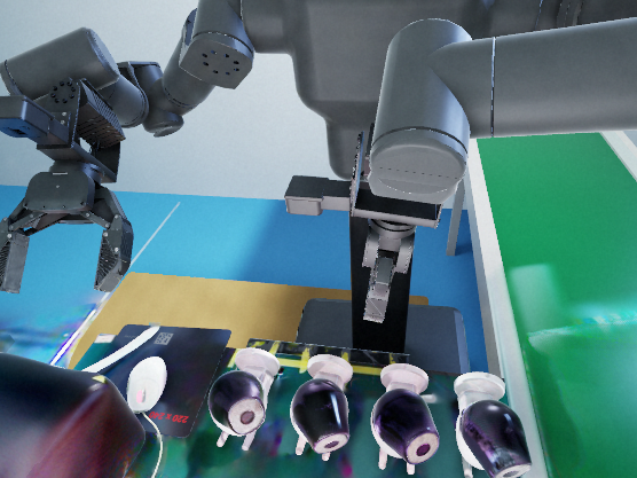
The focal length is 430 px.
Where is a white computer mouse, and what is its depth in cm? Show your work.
Location: (140, 391)
Edges: (146, 359), (146, 411)
Size in pixels = 411 − 359 = 52 px
True size ≈ 9.3 cm
Distance from the camera = focal length × true size ÷ size in pixels = 430 × 9.3 ÷ 52 = 76.9 cm
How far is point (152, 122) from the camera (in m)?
0.805
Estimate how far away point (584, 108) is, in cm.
29.2
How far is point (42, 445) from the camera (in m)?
0.501
